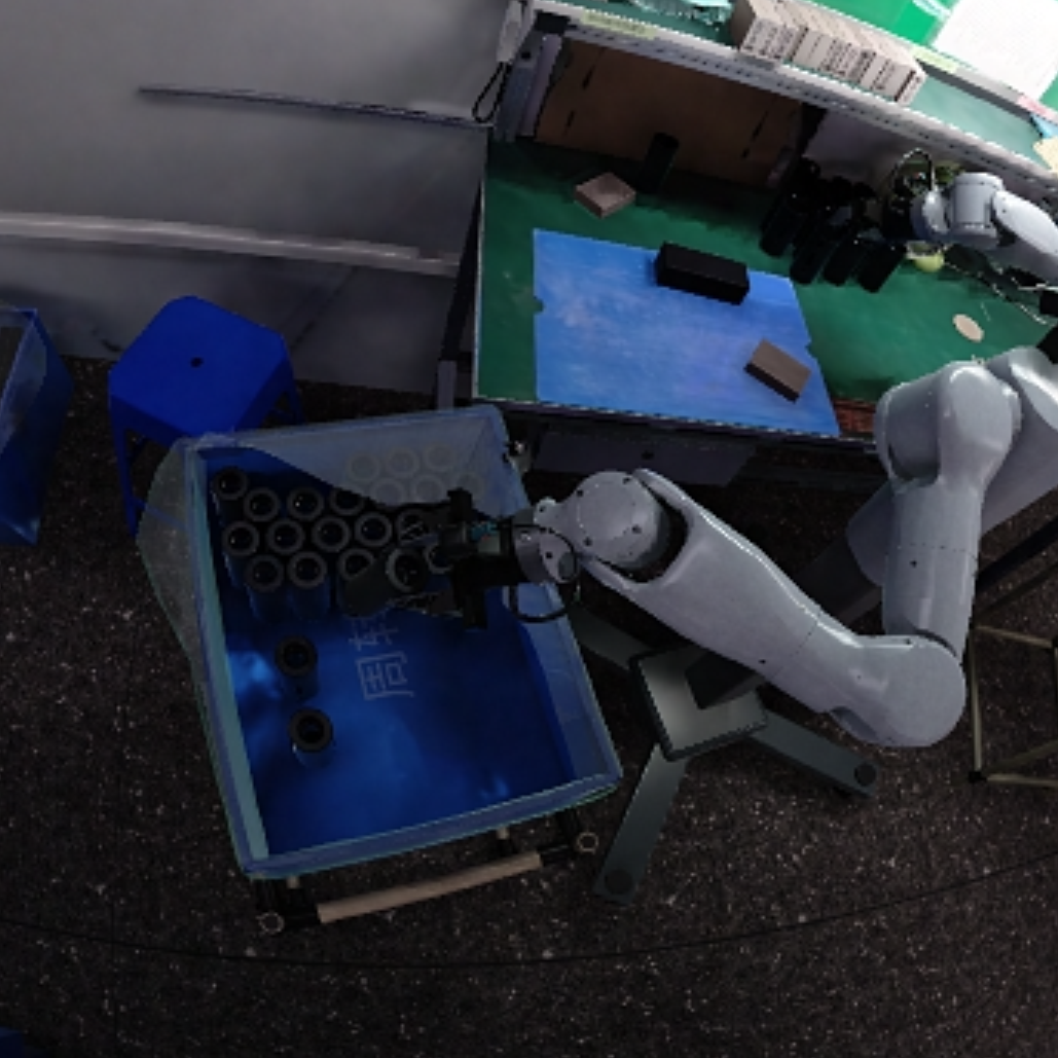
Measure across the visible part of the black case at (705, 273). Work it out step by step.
Actual span ~ 16.4 cm
Opposite edges: (654, 261), (749, 285)
Span in the image = sqrt((749 - 654)**2 + (285 - 261)**2) = 98 px
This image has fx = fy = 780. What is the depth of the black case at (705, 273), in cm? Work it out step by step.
Depth = focal length * actual span / span in the image = 780 * 16.4 / 98 = 130.5 cm
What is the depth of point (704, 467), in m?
1.25
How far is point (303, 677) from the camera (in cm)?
80.4
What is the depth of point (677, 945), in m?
1.47
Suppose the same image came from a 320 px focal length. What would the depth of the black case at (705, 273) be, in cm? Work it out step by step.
Depth = focal length * actual span / span in the image = 320 * 16.4 / 98 = 53.6 cm
